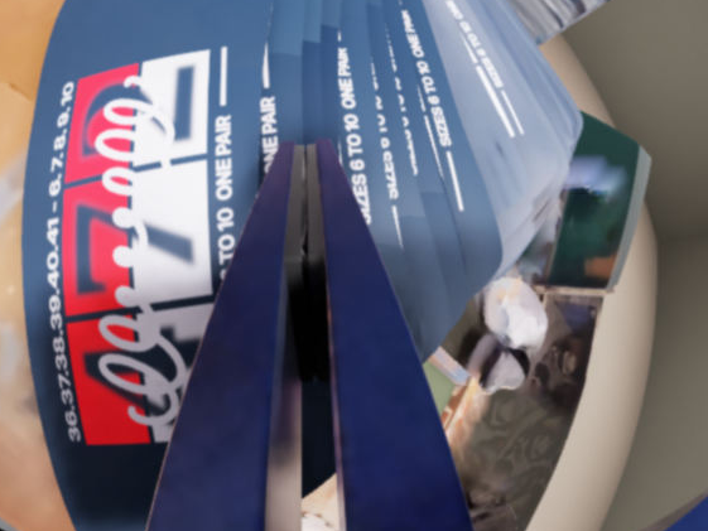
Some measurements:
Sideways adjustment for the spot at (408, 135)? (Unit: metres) right 0.036 metres
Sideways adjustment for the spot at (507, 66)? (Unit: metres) right 0.107 metres
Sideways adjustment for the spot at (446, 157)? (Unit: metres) right 0.053 metres
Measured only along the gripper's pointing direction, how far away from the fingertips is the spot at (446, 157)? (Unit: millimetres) approx. 39 millimetres
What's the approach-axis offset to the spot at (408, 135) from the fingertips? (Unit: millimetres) approx. 37 millimetres
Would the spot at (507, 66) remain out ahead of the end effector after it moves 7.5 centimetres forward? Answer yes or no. yes
